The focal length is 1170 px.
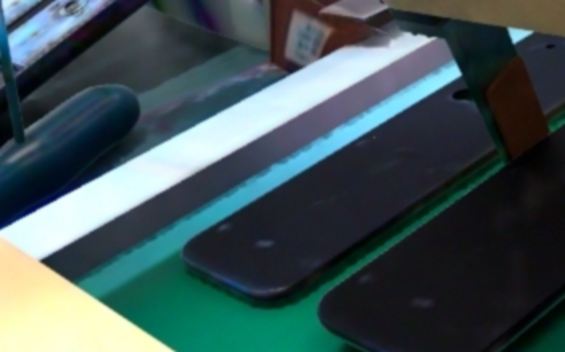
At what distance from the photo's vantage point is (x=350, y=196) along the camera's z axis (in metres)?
0.536

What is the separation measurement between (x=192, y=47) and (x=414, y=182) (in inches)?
12.80

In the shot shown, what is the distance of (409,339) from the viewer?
0.409 meters

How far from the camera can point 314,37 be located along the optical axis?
70.1cm

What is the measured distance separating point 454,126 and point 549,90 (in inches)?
2.16

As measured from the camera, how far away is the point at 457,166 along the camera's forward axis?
1.773 feet

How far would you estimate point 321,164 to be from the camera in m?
0.571

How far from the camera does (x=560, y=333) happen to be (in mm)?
428

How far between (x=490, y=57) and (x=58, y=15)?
1.181ft

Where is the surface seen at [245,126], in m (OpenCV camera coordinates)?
(-0.019, -0.026, 0.602)

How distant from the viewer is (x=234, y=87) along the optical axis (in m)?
0.739

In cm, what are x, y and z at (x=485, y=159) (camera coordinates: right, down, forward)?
(9.4, -0.8, 54.4)

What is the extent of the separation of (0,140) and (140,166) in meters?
0.192

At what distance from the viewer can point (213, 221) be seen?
0.557m

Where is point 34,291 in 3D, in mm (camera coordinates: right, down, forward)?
(-97, 45, 455)

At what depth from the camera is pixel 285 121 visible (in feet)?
1.957

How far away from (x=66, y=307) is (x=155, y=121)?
0.290 metres

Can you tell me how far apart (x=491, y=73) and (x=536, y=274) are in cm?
9.8
